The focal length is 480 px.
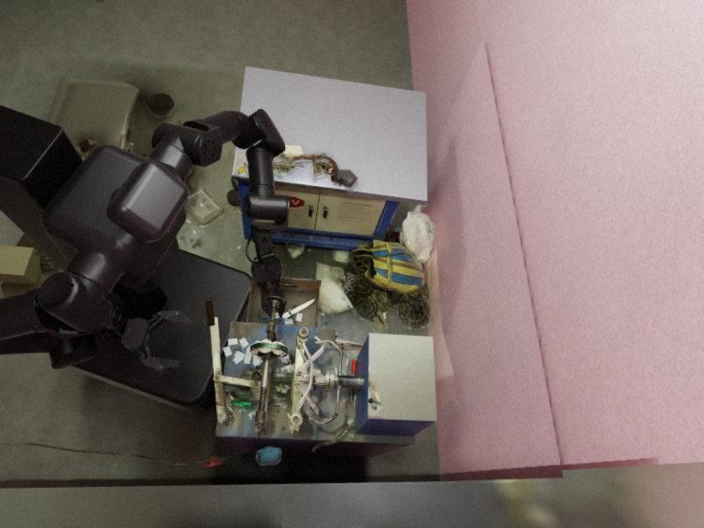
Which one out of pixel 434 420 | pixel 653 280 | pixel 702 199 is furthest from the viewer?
pixel 434 420

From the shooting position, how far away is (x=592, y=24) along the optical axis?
3.824 feet

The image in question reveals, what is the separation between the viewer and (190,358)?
183.7 centimetres

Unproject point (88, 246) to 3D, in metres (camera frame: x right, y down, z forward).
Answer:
(-0.553, -0.038, 1.007)

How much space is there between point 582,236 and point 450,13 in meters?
1.592

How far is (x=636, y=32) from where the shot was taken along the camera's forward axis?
1011 millimetres

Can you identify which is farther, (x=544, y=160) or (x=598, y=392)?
(x=544, y=160)

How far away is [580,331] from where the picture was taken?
3.815 feet

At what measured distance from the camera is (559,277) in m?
1.264

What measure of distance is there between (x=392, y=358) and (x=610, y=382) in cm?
49.0

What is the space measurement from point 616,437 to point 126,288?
1.419 metres

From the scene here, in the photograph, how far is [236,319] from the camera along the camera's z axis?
1.925 metres

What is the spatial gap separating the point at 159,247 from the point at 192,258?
88.1 centimetres

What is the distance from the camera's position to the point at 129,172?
1.076 m

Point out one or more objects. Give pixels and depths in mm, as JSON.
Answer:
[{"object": "white sack", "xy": [422, 223], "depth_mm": 2228}, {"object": "yellow striped bag", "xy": [385, 274], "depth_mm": 2169}, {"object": "clear plastic tray", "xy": [198, 204], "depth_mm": 2466}, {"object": "tan carton", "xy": [14, 267], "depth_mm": 2093}]

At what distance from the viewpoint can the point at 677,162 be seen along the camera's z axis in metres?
0.888

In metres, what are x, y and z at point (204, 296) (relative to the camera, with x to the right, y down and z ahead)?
(-0.597, 0.132, 1.947)

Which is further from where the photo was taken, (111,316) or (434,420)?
(434,420)
